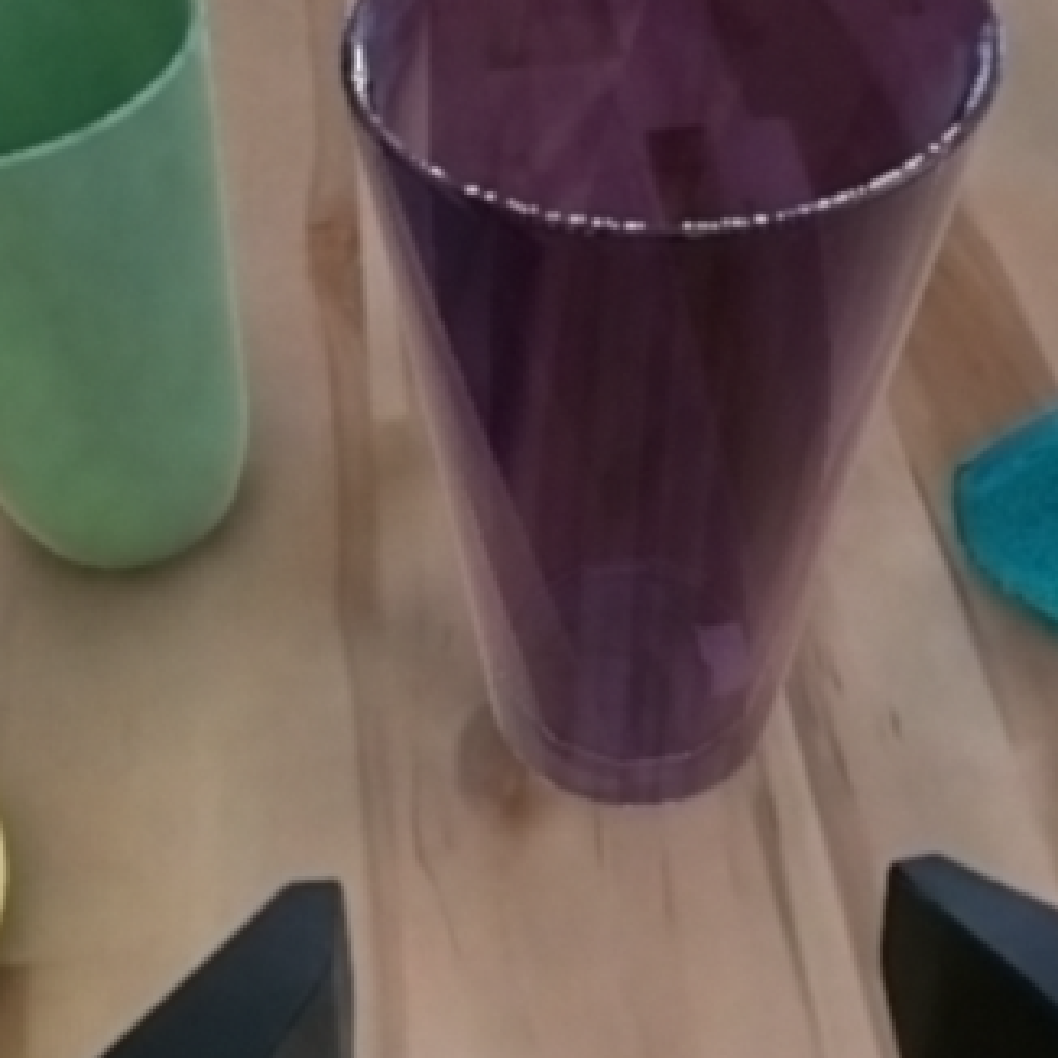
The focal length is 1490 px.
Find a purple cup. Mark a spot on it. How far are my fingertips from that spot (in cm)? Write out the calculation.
Where the fingertips would meet: at (615, 935), depth ≈ 11.2 cm
Purple cup: at (647, 82), depth ≈ 25.3 cm
Ahead = object depth − fingertip depth = 25.3 − 11.2 = 14.1 cm
Right of the fingertips ≈ 1.9 cm
Down from the fingertips ≈ -11.9 cm
Straight-line distance = √(ahead² + right² + down²) = √(14.1² + 1.9² + (-11.9)²) = 18.5 cm
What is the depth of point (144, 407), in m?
0.31
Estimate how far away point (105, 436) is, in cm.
31.3
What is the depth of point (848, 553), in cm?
35.2
